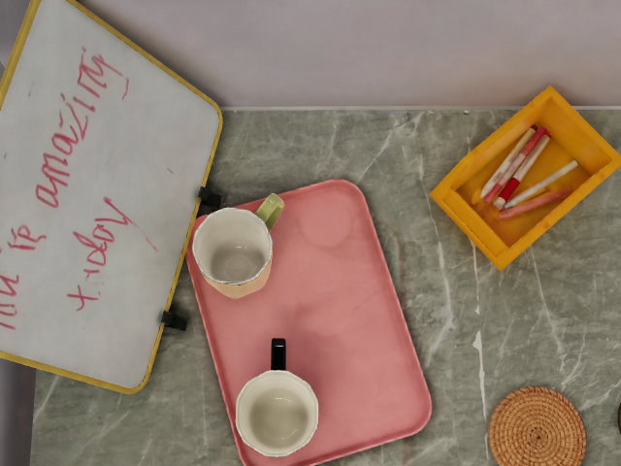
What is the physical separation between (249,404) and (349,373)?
122mm

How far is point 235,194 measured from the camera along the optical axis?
40.33 inches

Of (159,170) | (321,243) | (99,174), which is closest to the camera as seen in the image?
(99,174)

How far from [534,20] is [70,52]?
46.5 cm

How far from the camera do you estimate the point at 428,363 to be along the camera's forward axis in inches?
38.47

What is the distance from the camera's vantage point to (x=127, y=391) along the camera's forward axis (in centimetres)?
91.7

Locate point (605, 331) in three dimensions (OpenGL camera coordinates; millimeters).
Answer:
(341, -114, -991)

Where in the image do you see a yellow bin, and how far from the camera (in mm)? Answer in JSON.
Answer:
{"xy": [581, 147], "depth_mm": 1002}

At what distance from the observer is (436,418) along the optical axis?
3.154ft

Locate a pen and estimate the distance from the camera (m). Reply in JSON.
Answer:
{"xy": [533, 142], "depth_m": 1.035}

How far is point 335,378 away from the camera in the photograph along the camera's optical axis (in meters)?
0.968

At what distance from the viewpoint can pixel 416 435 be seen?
37.65 inches

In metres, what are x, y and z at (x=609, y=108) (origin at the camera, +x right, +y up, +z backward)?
(0.377, 0.157, -1.078)

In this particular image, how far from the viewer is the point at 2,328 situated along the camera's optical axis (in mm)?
796

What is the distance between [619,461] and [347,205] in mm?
420

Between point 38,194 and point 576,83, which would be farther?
point 576,83

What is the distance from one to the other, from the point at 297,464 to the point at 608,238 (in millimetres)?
451

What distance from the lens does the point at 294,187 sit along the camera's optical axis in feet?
3.373

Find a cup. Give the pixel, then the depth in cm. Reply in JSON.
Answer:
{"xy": [276, 426], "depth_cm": 94.3}

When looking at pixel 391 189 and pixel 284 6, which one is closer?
pixel 284 6
